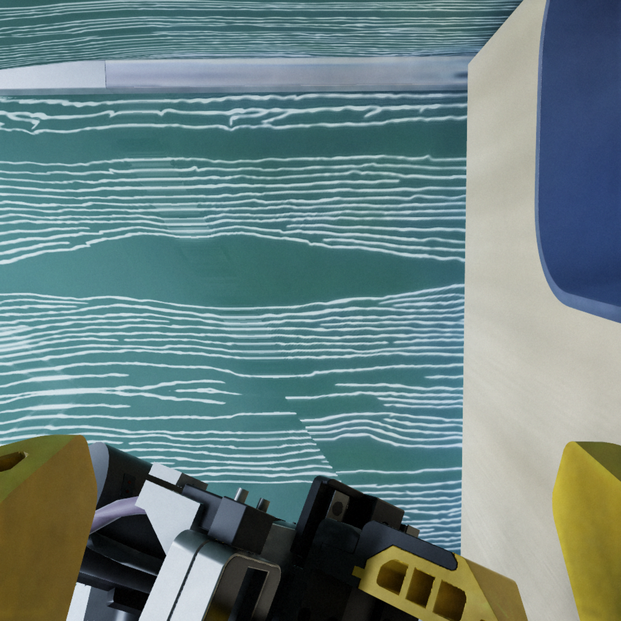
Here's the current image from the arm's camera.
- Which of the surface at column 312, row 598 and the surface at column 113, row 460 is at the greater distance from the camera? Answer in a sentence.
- The surface at column 113, row 460 is farther.
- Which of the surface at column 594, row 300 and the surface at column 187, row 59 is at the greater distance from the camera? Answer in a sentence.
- The surface at column 187, row 59 is farther.
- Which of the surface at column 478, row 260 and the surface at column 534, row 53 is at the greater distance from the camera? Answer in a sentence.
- The surface at column 478, row 260 is farther.
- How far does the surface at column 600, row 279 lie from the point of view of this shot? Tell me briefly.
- Depth: 0.299 meters.
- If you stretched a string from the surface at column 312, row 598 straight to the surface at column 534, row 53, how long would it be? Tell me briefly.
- Estimated: 0.462 meters.
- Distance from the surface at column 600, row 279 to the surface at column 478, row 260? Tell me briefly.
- Around 0.434 meters, point to point.
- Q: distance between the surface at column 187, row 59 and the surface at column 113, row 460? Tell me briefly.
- 0.639 meters
